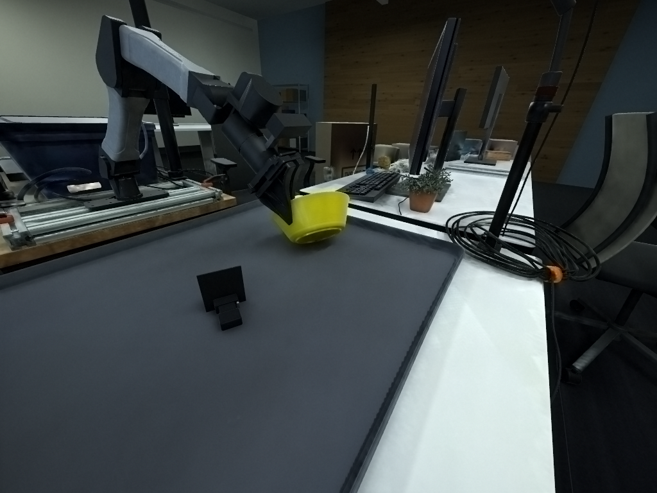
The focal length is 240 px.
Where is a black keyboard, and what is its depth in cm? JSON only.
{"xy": [374, 187], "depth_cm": 94.2}
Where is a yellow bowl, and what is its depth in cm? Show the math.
Pixel: (308, 215)
Edge pixels: (279, 226), (347, 209)
Size in the image = √((347 - 279)² + (226 - 209)²) = 70 px
True size ≈ 15.0 cm
Depth = focal length × true size / size in the image = 240 × 15.0 / 70 = 51.4 cm
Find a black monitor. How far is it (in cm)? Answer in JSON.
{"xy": [434, 99], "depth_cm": 62.5}
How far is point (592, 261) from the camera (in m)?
1.041
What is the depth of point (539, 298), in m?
0.436
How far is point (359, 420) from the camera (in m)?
0.249
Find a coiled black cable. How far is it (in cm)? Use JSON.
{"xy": [555, 272], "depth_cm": 46.4}
